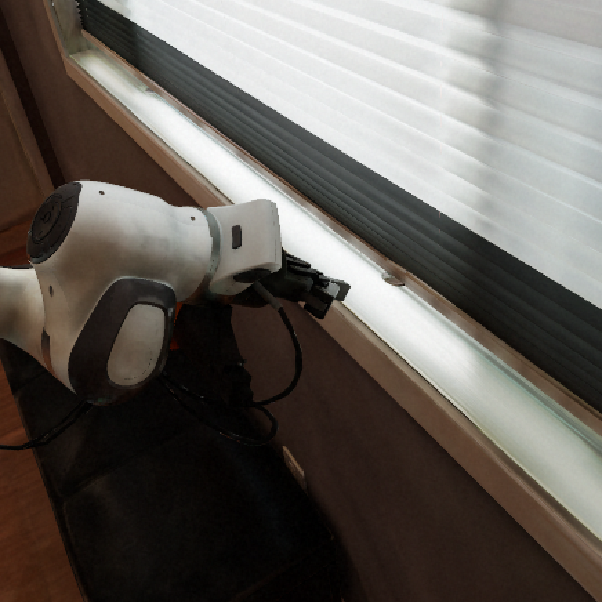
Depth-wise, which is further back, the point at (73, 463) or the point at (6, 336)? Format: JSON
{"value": "point at (73, 463)"}
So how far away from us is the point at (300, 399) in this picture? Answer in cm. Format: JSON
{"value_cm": 116.0}
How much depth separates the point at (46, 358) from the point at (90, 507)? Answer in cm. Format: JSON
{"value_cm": 83.5}
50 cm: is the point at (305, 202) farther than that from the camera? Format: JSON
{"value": true}
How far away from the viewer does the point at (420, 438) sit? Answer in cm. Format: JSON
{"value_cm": 79.4}
